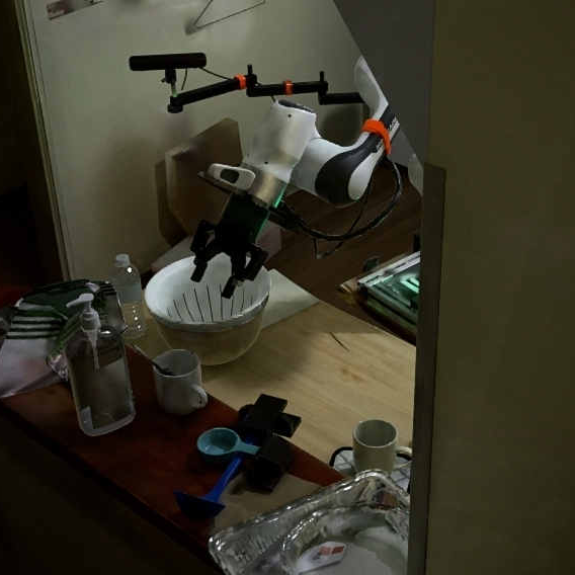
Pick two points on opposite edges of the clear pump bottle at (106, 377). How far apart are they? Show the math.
Actual size ≈ 9.7 cm
Edge pixels: (71, 384), (128, 373)
Size in pixels = √((128 − 71)² + (384 − 373)²) = 58 px
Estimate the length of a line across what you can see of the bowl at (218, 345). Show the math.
Actual size ≈ 21.0 cm
Edge pixels: (161, 338), (262, 326)
Size in pixels = √((262 − 161)² + (338 − 326)²) = 102 px
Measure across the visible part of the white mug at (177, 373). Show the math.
Actual size ≈ 11.8 cm
Edge pixels: (173, 349), (185, 415)
Size in pixels = √((185 − 173)² + (415 − 349)²) = 67 px
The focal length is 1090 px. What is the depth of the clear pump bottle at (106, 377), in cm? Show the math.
Depth = focal length × actual size / size in pixels = 1090 × 9.7 / 58 = 182.3 cm
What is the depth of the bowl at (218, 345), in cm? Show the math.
Depth = focal length × actual size / size in pixels = 1090 × 21.0 / 102 = 224.4 cm
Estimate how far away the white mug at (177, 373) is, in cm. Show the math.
Depth = focal length × actual size / size in pixels = 1090 × 11.8 / 67 = 192.0 cm
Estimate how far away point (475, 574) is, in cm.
137.4
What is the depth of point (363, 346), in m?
2.397
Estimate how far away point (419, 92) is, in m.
1.096
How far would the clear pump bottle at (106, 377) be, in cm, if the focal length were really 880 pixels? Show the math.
Depth = focal length × actual size / size in pixels = 880 × 9.7 / 58 = 147.2 cm
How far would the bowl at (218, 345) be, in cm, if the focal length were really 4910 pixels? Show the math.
Depth = focal length × actual size / size in pixels = 4910 × 21.0 / 102 = 1010.9 cm
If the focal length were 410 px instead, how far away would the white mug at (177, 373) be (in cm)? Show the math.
Depth = focal length × actual size / size in pixels = 410 × 11.8 / 67 = 72.2 cm
